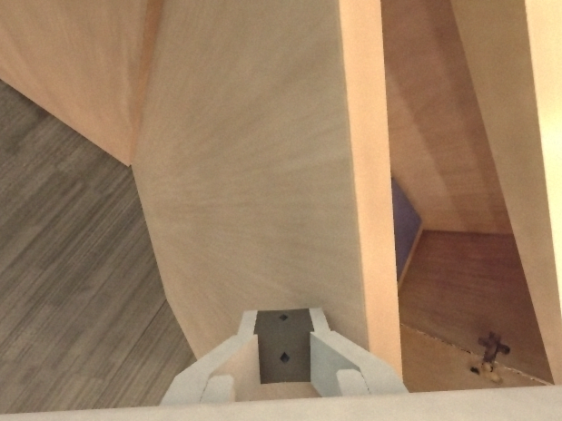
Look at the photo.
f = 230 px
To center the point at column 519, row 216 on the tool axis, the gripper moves 14.8 cm right and 3.6 cm up.
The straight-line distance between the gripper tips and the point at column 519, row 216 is 16.3 cm.
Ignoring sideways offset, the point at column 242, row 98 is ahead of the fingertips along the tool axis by 2.6 cm.
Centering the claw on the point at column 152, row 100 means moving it 13.4 cm left and 14.5 cm up.
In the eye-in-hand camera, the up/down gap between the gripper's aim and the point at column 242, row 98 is 9.1 cm up.
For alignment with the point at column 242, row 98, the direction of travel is left.
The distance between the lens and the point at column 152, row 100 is 24.3 cm.
